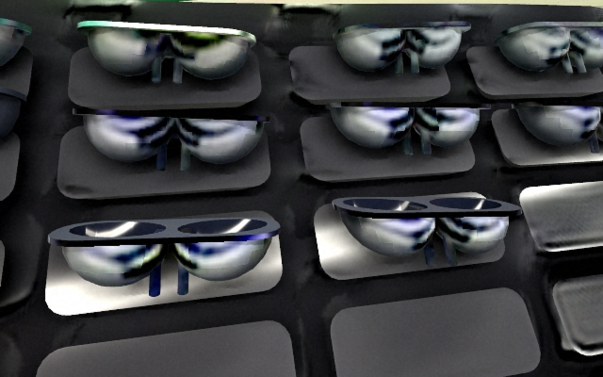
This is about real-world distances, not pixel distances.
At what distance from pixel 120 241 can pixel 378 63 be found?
98 millimetres

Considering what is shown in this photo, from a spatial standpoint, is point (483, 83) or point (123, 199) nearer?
point (123, 199)

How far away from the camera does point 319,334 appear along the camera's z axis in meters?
0.101

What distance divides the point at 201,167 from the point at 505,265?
103 millimetres

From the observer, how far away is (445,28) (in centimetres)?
12.4

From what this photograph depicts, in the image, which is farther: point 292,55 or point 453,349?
point 292,55

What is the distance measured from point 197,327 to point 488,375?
0.082 metres

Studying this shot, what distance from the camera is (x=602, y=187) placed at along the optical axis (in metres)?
0.128

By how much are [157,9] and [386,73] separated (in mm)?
89

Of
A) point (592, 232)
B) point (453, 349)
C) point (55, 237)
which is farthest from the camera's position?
point (592, 232)

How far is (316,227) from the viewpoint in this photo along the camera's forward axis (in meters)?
0.107

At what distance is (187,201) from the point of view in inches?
4.37

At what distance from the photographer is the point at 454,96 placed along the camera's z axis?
0.141 meters

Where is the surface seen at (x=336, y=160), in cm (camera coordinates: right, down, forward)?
(1.2, -0.9, 11.6)

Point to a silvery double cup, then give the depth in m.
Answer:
(207, 60), 0.109 m

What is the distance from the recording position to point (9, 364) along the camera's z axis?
0.088 metres

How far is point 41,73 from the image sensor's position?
0.121 m

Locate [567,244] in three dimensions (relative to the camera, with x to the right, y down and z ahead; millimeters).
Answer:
(89, 19, 118)
